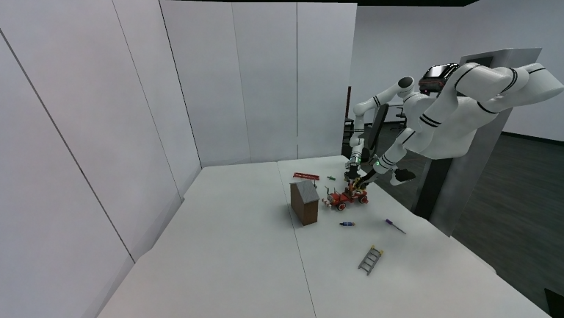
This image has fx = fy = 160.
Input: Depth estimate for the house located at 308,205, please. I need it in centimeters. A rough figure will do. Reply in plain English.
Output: It's 70 cm away.
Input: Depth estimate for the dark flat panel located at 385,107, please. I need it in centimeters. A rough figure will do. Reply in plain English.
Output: It's 179 cm away.
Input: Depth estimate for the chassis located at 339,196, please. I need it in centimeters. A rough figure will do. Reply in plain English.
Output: It's 81 cm away.
